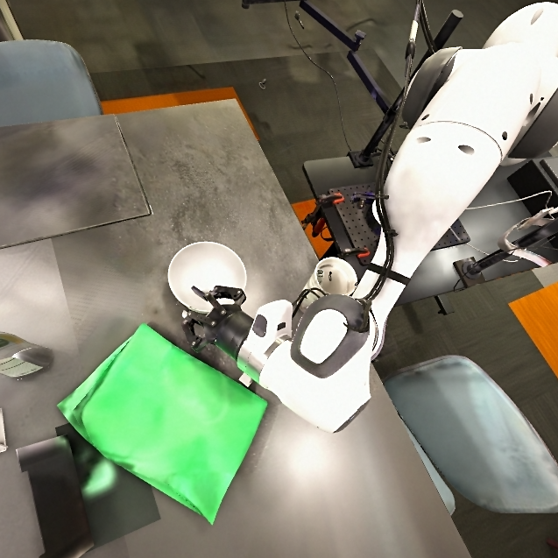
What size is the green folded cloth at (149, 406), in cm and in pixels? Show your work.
Real size: about 34.4 cm
Edge pixels: (94, 371), (240, 464)
Size in pixels = sqrt((240 - 94)^2 + (464 - 371)^2) = 173 px
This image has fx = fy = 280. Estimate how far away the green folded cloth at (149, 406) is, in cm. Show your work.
Distance = focal length * real size / size in pixels = 280 * 34.4 / 173 = 55.7 cm
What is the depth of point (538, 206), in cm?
109.0
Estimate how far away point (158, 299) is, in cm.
66.2
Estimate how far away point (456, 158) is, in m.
0.308
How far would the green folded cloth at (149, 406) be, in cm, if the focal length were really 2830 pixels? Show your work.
Distance = focal length * real size / size in pixels = 2830 * 34.4 / 173 = 562.7 cm
